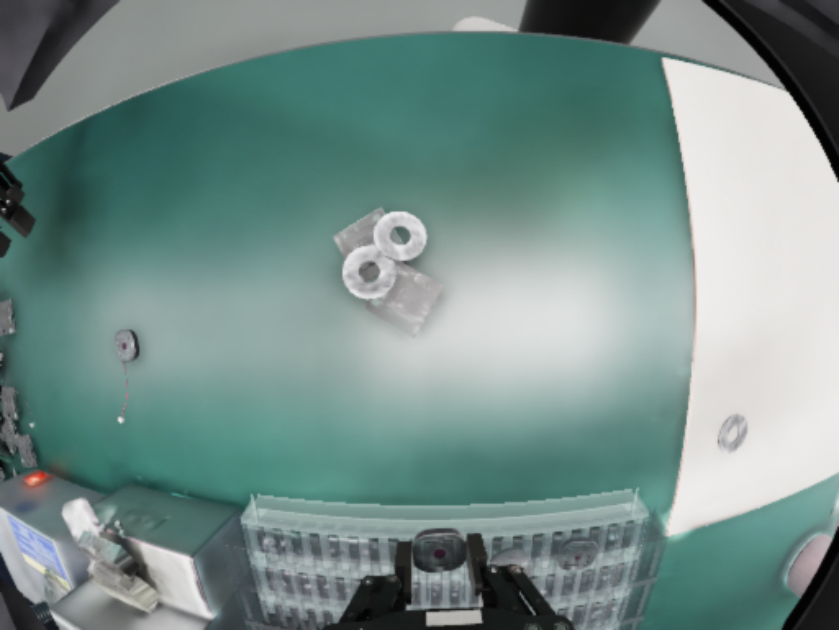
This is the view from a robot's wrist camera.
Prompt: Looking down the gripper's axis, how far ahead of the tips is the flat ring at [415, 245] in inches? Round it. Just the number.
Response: 4

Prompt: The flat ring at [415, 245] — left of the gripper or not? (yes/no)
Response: yes

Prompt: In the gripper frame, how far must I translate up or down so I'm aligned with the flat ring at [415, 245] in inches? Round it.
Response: 6 up

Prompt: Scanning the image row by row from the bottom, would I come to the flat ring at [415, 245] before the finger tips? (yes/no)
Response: no

